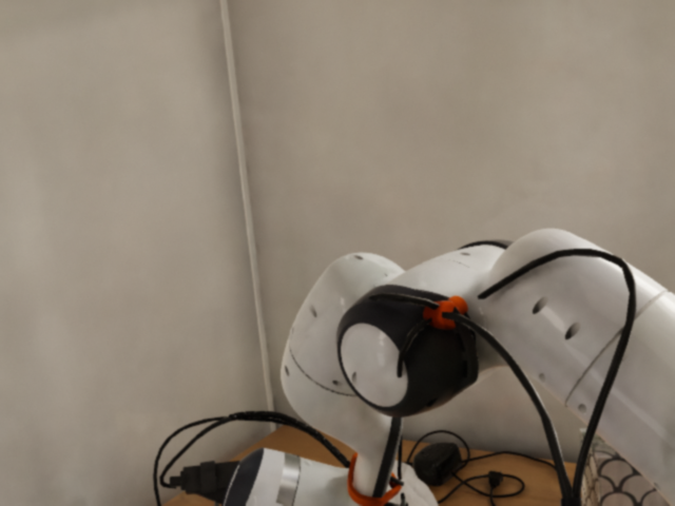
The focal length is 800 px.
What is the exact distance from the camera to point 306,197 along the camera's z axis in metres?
1.650

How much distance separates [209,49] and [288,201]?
34.7 cm

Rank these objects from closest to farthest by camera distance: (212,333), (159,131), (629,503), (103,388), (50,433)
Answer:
(629,503)
(50,433)
(103,388)
(159,131)
(212,333)

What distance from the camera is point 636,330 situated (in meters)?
0.525

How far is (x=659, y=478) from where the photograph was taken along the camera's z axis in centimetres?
51.8

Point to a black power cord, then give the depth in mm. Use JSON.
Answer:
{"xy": [494, 480], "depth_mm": 1363}

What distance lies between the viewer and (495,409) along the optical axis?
4.977ft

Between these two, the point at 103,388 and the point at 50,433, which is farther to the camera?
the point at 103,388

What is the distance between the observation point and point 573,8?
127.3 cm

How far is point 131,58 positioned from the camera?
1449 mm

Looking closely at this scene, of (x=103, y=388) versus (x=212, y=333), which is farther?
(x=212, y=333)

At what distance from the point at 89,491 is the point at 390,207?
74.8cm

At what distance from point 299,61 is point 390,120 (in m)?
0.235

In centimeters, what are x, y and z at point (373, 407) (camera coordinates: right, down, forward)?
(2.8, 12.0, 62.5)

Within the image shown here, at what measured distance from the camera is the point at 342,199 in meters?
1.604

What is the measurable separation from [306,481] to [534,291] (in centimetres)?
46.4

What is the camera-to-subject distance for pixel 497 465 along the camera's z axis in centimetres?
145.1

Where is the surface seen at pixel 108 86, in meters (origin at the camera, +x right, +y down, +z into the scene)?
(-0.401, -0.291, 1.406)
